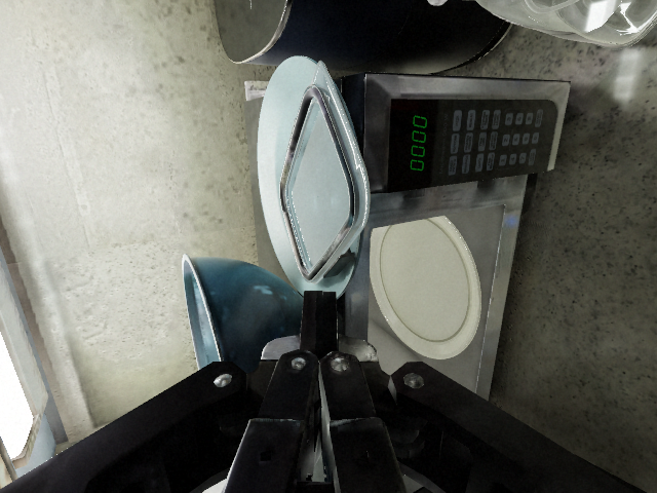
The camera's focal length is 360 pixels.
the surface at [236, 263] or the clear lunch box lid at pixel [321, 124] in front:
clear lunch box lid at pixel [321, 124]
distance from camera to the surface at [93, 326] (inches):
22.0
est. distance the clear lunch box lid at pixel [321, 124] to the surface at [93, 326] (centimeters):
50.9
